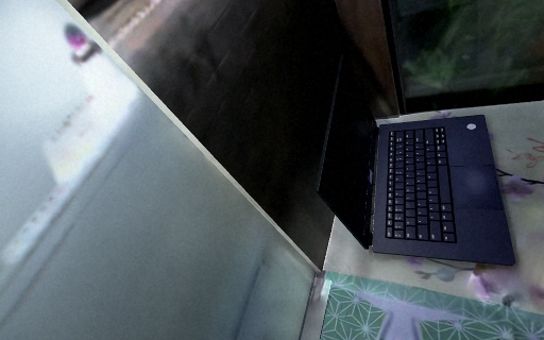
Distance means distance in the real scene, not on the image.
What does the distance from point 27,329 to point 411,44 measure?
0.789 m

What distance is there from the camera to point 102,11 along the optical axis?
0.222 meters

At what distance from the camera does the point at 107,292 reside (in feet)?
0.783

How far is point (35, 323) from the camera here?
0.646 feet

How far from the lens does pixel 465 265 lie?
0.505 metres

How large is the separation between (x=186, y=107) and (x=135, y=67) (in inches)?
2.42

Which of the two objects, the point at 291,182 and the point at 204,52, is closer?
the point at 204,52

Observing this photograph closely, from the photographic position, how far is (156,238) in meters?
0.278

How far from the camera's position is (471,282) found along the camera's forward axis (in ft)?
1.600

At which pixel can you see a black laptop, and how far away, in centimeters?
[426,193], 58.8 centimeters

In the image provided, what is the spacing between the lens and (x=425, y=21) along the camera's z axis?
61.1cm

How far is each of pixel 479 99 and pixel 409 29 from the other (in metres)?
0.271

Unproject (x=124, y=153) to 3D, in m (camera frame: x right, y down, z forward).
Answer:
(-0.131, -0.015, 0.250)

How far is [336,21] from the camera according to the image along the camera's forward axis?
0.608 meters

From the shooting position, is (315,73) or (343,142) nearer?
(343,142)

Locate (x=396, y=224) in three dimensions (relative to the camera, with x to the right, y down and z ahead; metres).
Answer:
(0.253, 0.111, 0.572)

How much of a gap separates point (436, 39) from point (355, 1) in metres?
0.221

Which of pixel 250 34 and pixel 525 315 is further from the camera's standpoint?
pixel 525 315
